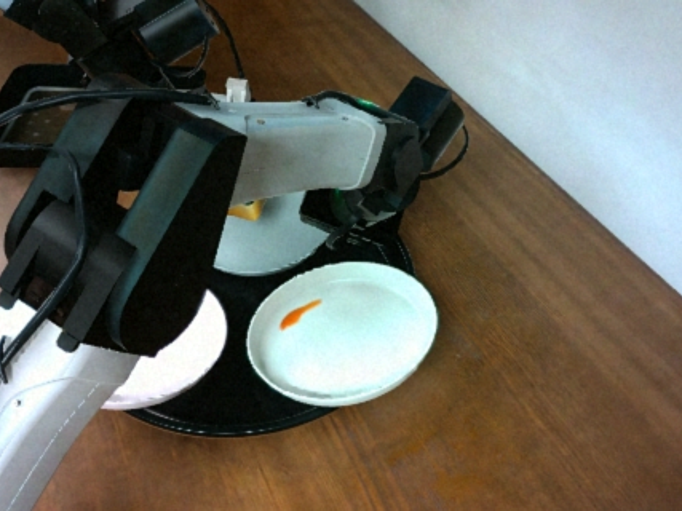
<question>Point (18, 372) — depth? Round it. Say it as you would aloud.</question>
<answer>fourteen inches</answer>
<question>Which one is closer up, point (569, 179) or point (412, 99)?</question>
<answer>point (412, 99)</answer>
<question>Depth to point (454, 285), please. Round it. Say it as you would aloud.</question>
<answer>thirty inches</answer>
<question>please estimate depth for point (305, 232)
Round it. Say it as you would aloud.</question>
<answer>thirty-one inches</answer>
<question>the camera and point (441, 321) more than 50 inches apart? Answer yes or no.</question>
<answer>no</answer>
